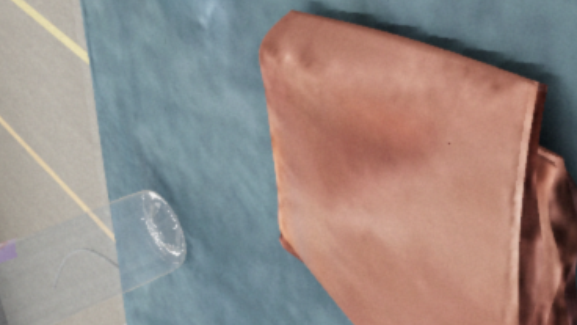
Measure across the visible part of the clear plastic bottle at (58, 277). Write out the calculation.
True span ≈ 5.3 cm
Edges: (37, 230), (75, 313)
Span in pixels = √((75 - 37)² + (313 - 230)²) = 91 px
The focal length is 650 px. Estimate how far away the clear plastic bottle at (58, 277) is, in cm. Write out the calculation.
Depth = focal length · true span / span in pixels = 650 · 5.3 / 91 = 37.9 cm
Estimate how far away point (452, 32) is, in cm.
21.1
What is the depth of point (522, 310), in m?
0.205
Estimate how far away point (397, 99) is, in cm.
21.1
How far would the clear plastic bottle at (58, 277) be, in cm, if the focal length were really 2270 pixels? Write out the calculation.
Depth = focal length · true span / span in pixels = 2270 · 5.3 / 91 = 132.2 cm
